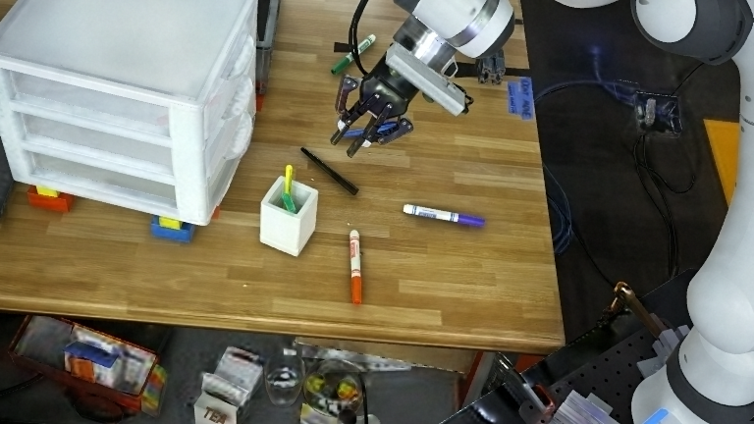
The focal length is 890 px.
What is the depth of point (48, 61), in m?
1.21
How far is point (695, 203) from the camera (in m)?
2.65
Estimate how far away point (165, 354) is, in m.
1.95
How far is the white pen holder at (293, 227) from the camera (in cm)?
146.2
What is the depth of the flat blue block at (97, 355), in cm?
192.5
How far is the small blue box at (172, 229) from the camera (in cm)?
136.6
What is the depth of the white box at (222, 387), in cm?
179.7
